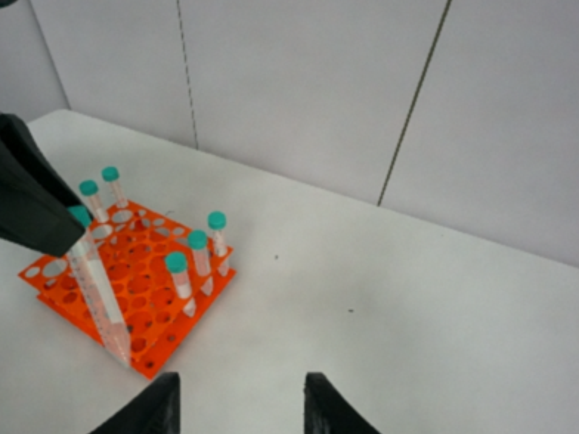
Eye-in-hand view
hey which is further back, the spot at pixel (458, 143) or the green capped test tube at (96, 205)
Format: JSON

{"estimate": "spot at pixel (458, 143)"}

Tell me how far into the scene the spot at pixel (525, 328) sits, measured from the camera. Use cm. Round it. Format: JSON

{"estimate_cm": 43}

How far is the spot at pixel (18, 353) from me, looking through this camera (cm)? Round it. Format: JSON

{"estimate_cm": 35}

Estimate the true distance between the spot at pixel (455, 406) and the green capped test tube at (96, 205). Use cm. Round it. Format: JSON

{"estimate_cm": 49}

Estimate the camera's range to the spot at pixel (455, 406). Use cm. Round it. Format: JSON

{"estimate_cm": 36}

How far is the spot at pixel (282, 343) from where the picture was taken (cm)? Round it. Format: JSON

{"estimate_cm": 39}

